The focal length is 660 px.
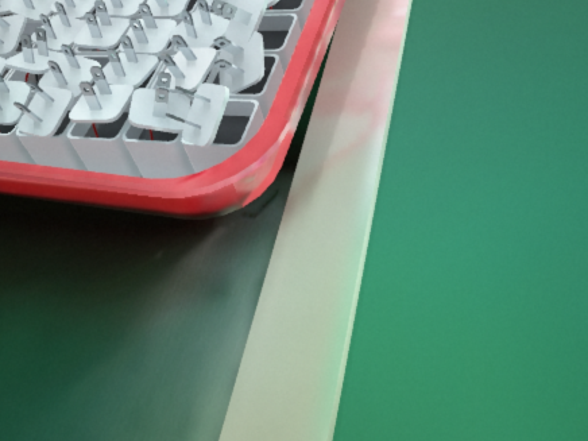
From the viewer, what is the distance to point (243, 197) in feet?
1.03

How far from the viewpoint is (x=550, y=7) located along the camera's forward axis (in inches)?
15.10

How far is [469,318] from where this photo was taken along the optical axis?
273mm

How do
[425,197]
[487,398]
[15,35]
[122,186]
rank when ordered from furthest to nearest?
[15,35] → [425,197] → [122,186] → [487,398]

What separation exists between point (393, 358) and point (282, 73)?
158 millimetres

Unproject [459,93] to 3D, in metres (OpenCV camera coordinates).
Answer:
(0.086, -0.066, 0.354)

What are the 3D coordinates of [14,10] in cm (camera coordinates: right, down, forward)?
(-18.0, -13.5, 41.1)

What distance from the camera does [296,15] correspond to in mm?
358

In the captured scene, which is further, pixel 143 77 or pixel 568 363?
pixel 143 77

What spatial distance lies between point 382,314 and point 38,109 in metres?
0.21

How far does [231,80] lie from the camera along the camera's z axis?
0.33 metres

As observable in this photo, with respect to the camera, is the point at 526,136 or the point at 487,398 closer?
the point at 487,398

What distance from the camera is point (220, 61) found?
0.32m

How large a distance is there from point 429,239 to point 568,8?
176 mm

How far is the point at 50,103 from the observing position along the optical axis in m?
0.34

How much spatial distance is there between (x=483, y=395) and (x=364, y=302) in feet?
0.20

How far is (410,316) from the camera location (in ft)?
0.91
